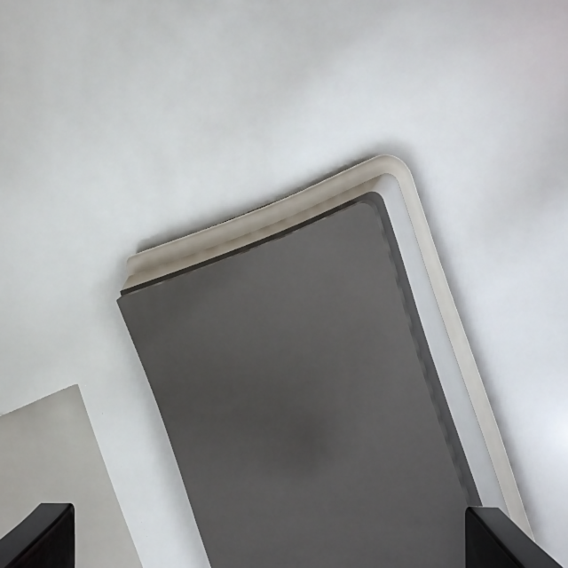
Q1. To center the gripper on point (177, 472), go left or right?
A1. Confirmed: left.

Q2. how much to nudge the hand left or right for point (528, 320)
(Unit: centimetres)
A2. Probably 8.1cm right.

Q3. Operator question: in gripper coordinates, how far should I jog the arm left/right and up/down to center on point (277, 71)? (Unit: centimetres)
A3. Go 0.1cm right and 12.6cm up.

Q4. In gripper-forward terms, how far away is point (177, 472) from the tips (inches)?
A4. Around 2.6in forward.

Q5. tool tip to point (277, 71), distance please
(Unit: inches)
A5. Something like 5.3in.

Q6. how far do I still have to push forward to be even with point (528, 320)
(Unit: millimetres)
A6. It's 45mm.

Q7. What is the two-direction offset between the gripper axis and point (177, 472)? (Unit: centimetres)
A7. Move 3.6cm left and 1.1cm down.

